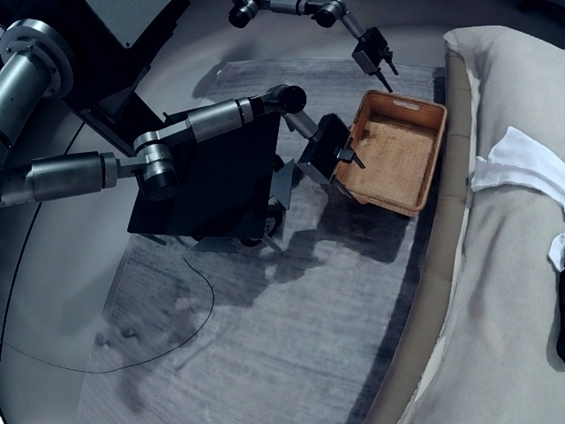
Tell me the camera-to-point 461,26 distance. 120.4 centimetres
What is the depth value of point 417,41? 123.7 centimetres
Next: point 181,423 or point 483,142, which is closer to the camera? point 483,142
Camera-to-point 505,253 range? 39.5 centimetres
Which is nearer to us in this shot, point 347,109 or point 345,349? point 345,349
